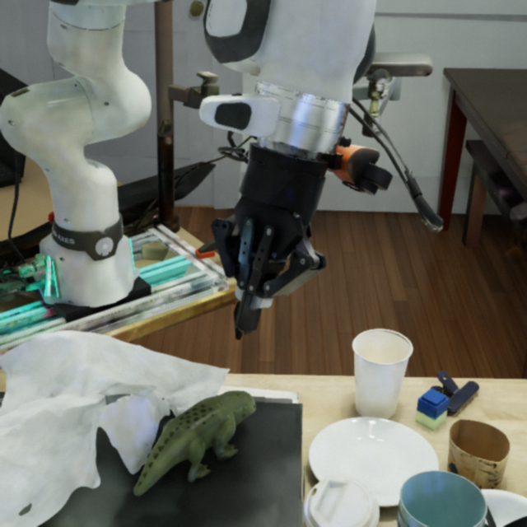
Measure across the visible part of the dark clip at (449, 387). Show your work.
Real size ≈ 5.7 cm
Edge pixels: (437, 375), (465, 403)
Size in the image = √((465 - 437)² + (403 - 375)²) = 40 px
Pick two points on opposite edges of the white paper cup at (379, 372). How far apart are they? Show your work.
Real size ≈ 6.9 cm
Edge pixels: (355, 370), (404, 376)
Size in the image = √((404 - 355)² + (376 - 370)²) = 49 px
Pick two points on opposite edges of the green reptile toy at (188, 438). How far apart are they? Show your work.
Real size ≈ 6.6 cm
Edge pixels: (175, 417), (210, 471)
Size in the image = √((210 - 175)² + (471 - 417)²) = 64 px
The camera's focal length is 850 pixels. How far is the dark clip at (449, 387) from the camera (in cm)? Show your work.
Depth = focal length · real size / size in the image = 850 · 5.7 / 40 = 121.1 cm
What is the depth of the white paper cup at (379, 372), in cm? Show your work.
Depth = focal length · real size / size in the image = 850 · 6.9 / 49 = 119.7 cm
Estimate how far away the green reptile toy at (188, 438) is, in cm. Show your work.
Depth = focal length · real size / size in the image = 850 · 6.6 / 64 = 87.7 cm
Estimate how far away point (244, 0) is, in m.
0.75
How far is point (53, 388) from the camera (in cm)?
91.0
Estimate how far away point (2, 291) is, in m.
1.57
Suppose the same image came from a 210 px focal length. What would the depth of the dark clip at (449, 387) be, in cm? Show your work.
Depth = focal length · real size / size in the image = 210 · 5.7 / 40 = 29.9 cm
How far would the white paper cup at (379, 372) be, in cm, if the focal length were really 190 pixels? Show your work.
Depth = focal length · real size / size in the image = 190 · 6.9 / 49 = 26.8 cm
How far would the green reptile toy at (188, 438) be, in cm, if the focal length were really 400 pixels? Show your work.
Depth = focal length · real size / size in the image = 400 · 6.6 / 64 = 41.2 cm
